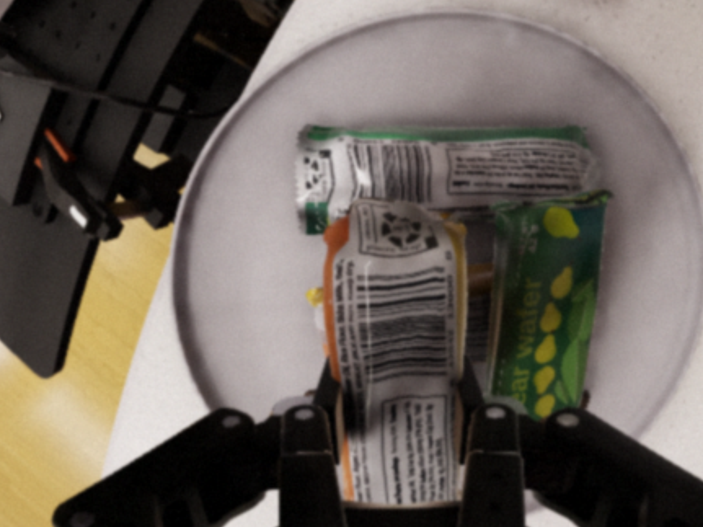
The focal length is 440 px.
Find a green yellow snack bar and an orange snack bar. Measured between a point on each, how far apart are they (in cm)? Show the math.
Green yellow snack bar: at (545, 286), depth ≈ 15.3 cm
Orange snack bar: at (390, 240), depth ≈ 12.4 cm
Gap across the image ≈ 5.9 cm
Depth gap = 15.3 - 12.4 = 2.9 cm
Total distance = sqrt(gap across the image^2 + depth gap^2) = sqrt(5.9^2 + 2.9^2) = 6.6 cm
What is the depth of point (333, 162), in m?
0.173
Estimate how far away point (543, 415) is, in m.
0.161
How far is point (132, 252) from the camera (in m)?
1.082
